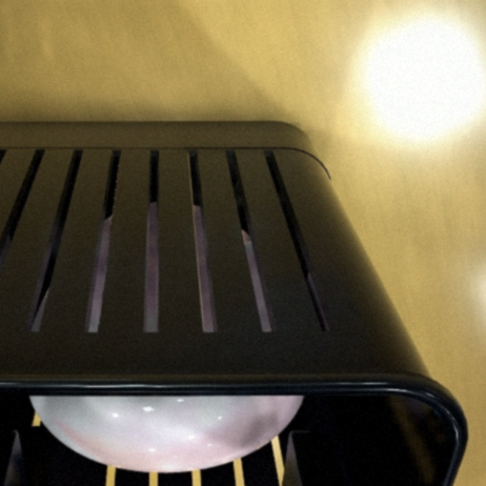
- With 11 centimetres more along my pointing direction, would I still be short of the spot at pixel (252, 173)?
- No
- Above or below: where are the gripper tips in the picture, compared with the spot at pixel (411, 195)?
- Below
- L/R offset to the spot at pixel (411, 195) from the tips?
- Right: 8.0 centimetres
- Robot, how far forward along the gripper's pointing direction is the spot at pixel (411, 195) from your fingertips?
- 9.7 centimetres
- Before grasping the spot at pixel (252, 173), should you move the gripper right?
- Yes
